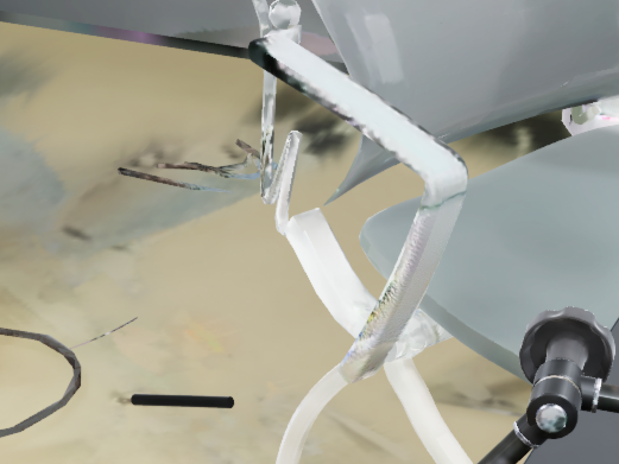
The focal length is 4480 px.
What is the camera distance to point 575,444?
11.818 feet

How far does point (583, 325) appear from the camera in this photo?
10.697ft

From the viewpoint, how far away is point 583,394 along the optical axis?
10.513 feet

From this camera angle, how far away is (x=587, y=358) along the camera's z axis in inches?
128.74

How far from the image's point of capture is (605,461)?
3.578 meters

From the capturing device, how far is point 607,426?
11.907 ft

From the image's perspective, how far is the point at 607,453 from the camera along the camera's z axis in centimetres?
358.8

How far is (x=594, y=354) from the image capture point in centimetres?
326.9

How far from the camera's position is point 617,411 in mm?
3210
